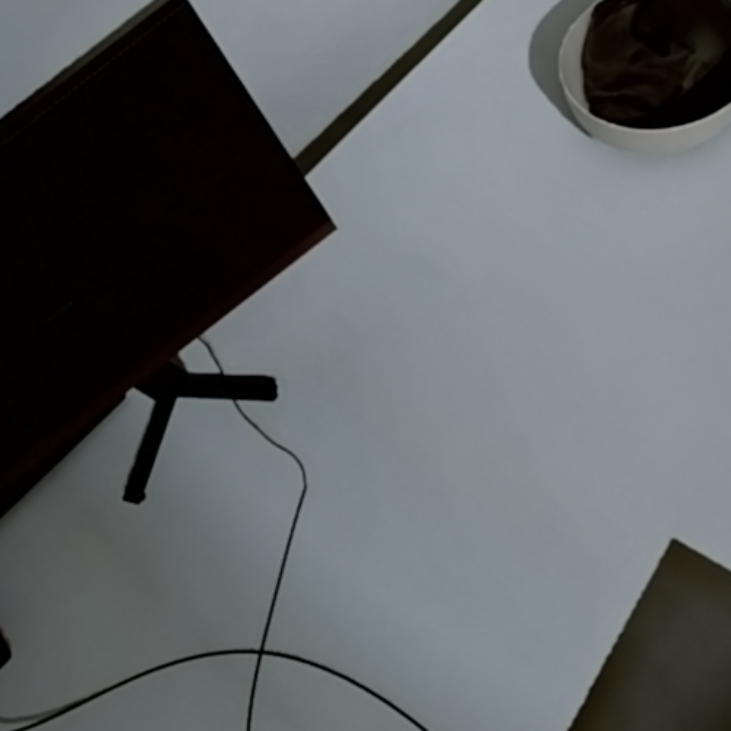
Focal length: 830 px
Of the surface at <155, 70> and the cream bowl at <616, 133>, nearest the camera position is the surface at <155, 70>.
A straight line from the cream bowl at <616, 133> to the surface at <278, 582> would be 58 centimeters long.
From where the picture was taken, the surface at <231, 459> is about 94 centimeters away.
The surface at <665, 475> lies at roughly 81 centimeters from the camera.
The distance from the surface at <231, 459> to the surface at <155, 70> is 46 centimeters.
